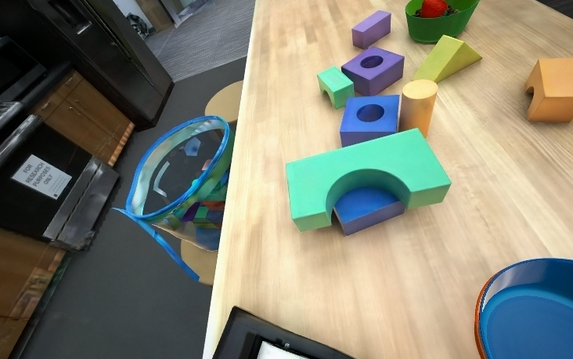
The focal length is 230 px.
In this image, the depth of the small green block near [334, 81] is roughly 16.0 inches.
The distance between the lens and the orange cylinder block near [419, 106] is 11.1 inches.
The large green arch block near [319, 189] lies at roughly 9.7 inches from the camera.
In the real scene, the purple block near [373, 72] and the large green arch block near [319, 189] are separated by 10.3 inches, point to point.
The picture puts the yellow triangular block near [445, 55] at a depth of 14.2 inches.
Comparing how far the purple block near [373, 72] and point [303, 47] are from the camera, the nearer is the purple block near [373, 72].
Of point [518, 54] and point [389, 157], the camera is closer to point [389, 157].
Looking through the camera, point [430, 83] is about 11.1 inches away.
